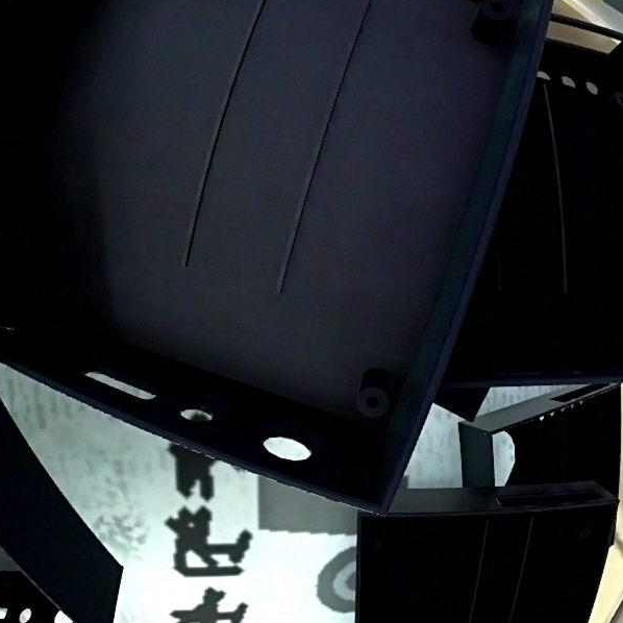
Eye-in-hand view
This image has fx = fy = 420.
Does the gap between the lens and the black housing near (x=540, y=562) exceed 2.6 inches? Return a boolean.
true
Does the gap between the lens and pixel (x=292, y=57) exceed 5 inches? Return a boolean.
false
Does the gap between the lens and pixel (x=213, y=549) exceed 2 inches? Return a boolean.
true
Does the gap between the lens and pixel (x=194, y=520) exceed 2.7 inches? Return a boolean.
true
